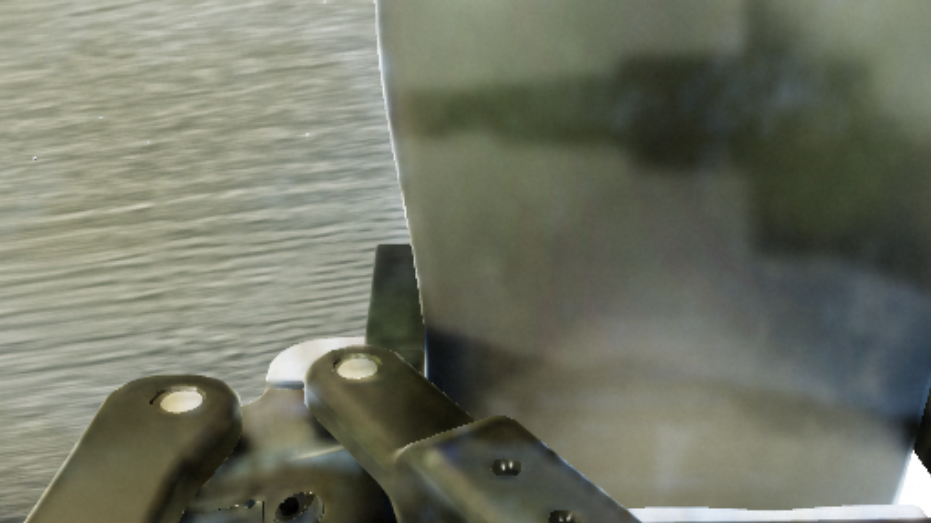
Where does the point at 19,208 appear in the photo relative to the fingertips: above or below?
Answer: Above.
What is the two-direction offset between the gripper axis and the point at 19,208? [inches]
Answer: Left: 7.7in, down: 2.9in.
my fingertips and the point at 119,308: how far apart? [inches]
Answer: ~12.5in.
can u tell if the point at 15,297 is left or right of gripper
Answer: Left.
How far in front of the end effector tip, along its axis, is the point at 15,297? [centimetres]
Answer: ~24.1cm.
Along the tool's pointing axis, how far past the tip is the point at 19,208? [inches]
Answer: ~9.5in.
